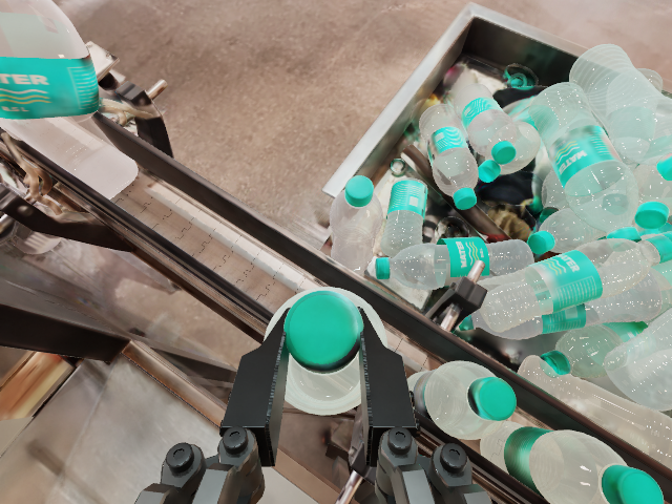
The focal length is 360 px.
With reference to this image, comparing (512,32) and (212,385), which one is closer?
(512,32)

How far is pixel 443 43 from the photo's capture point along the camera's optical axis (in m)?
0.652

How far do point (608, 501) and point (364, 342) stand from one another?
0.879ft

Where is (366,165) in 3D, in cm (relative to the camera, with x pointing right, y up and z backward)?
(4.9, 13.7, -57.2)

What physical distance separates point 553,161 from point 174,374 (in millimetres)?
675

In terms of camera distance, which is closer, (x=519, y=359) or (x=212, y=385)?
(x=519, y=359)

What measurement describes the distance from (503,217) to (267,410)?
22.00 inches

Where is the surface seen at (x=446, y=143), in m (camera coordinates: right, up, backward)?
(0.174, 0.171, -0.568)

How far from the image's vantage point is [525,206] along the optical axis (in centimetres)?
58.9

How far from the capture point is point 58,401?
58.3cm

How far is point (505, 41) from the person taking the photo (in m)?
0.688

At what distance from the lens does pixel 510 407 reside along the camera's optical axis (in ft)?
0.865

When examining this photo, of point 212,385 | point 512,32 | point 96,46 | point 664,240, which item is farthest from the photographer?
point 212,385

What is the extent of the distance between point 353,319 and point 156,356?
0.601 meters

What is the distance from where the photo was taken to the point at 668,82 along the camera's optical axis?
2.003 feet

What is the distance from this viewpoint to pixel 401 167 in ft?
2.125

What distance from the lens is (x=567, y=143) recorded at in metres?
0.492
